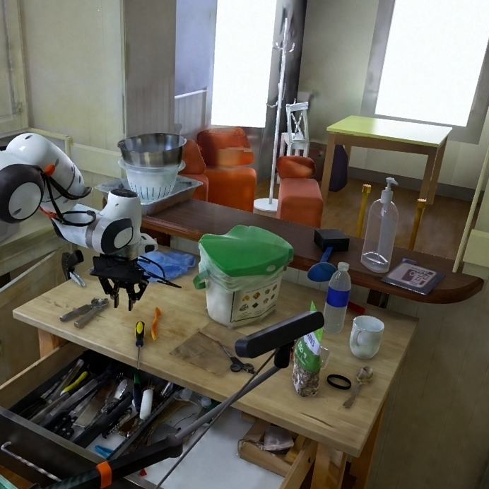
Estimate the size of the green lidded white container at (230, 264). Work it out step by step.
Actual size ≈ 31.6 cm
Edges: (221, 324), (254, 226)
Apparent size = √((254 − 221)² + (324 − 226)²) = 103 px
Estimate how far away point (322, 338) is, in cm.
160.5
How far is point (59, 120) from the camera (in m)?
2.201
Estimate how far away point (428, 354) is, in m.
1.822
